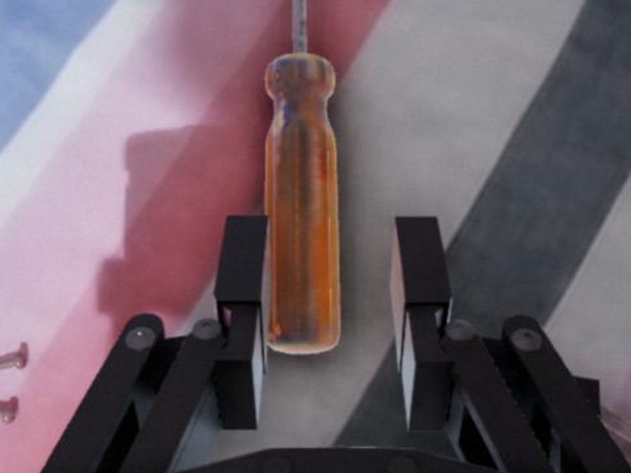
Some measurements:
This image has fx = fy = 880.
Which sits further from the lens, pixel (560, 436) or pixel (213, 28)?
pixel (213, 28)
Please report the distance between the lens and the orange screwdriver at (309, 181).
about 7.0 inches
Looking at this photo, what's the depth of pixel (310, 11)?
about 8.0 inches
Can you tell how far pixel (137, 103) is from the camera?
about 7.8 inches
I'd like the distance from the camera to pixel (630, 330).
about 7.4 inches
Can you measure pixel (630, 330) to pixel (560, 436)?
about 2.9 inches
